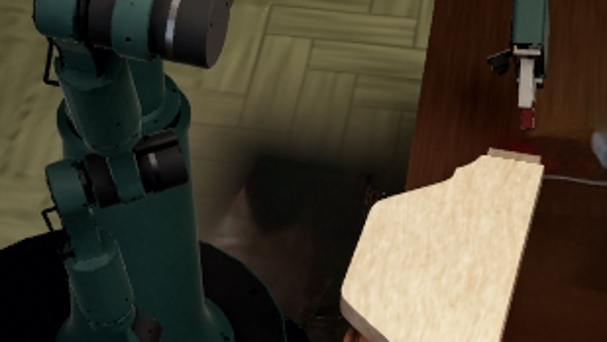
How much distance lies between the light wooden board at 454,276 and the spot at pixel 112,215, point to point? 0.45 metres
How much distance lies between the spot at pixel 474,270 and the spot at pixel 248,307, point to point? 0.36 metres
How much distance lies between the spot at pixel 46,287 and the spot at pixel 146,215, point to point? 0.35 metres
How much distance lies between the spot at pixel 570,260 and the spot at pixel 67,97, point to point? 0.92 metres
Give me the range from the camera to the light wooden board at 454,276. 2.36 metres
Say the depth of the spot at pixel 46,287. 2.53 metres
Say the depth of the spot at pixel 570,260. 2.43 metres
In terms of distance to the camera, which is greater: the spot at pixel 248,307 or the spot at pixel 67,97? The spot at pixel 248,307
